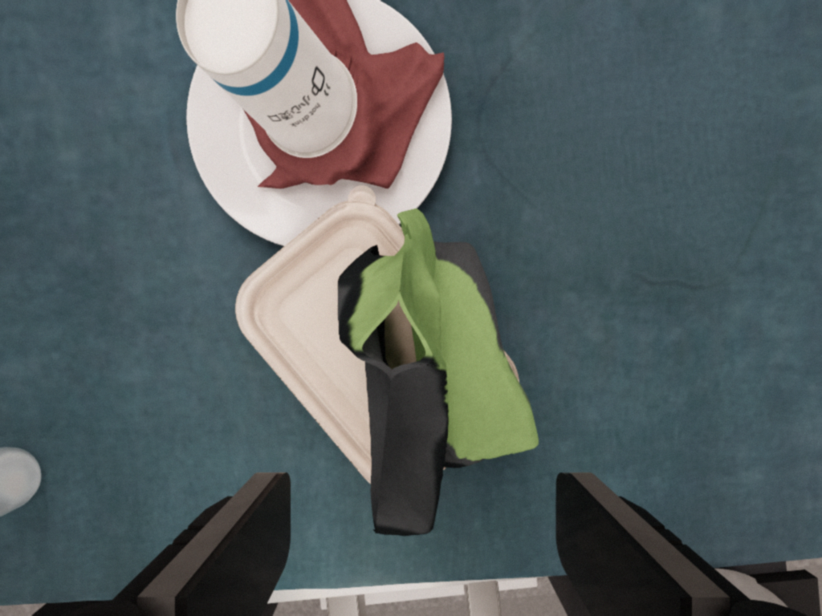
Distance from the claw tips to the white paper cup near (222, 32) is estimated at 0.22 m.
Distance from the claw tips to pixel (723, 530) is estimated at 0.35 m.
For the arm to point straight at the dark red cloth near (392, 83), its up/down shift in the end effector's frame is 0.21 m up.
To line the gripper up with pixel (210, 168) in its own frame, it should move 0.16 m left and 0.15 m up.
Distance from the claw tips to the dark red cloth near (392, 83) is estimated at 0.27 m.
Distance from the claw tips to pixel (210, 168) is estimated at 0.28 m.
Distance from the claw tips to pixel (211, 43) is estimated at 0.21 m.
